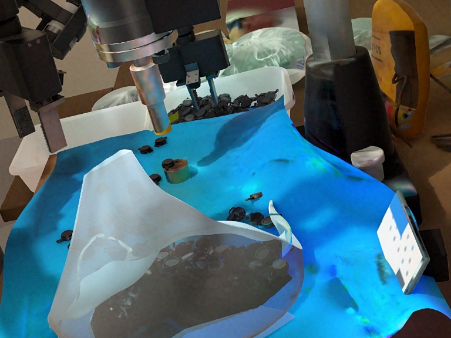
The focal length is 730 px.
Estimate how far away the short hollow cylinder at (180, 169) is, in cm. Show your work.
Actual size ~ 4.6 cm
Endpoints: (165, 175), (189, 167)
Size in the image = sqrt((189 - 165)**2 + (175 - 167)**2) = 25 px
Distance = focal length * actual size / size in the image = 730 * 4.6 / 25 = 134.3 cm
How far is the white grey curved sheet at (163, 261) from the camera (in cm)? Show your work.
Actual size ~ 30.6 cm
Endpoints: (71, 238), (298, 296)
Size in the image = sqrt((298 - 71)**2 + (296 - 238)**2) = 234 px
Distance = focal length * actual size / size in the image = 730 * 30.6 / 234 = 95.5 cm
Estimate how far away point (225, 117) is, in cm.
155.8
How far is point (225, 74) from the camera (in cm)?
185.7
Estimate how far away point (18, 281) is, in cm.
120.8
